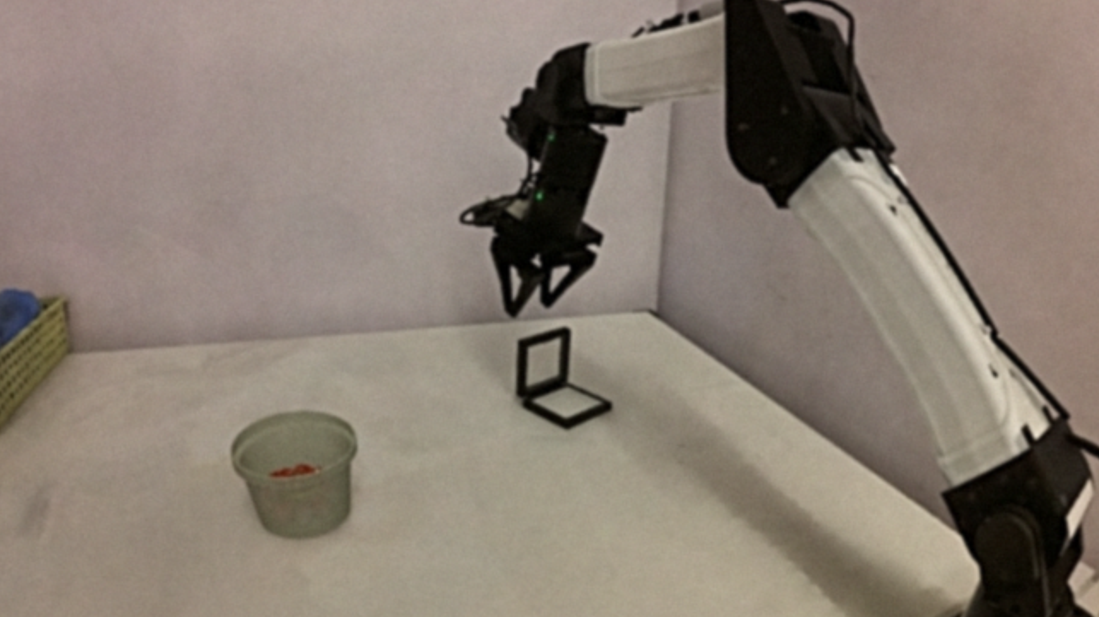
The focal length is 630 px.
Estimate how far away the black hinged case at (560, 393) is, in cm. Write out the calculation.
Actual size ≈ 10.6 cm
Endpoints: (529, 336), (578, 425)
Apparent size = sqrt((578 - 529)^2 + (425 - 336)^2) = 102 px
Depth = focal length * actual size / apparent size = 630 * 10.6 / 102 = 65.5 cm
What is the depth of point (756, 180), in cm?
36.6
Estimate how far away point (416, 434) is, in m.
0.599
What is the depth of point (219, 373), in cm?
68.0
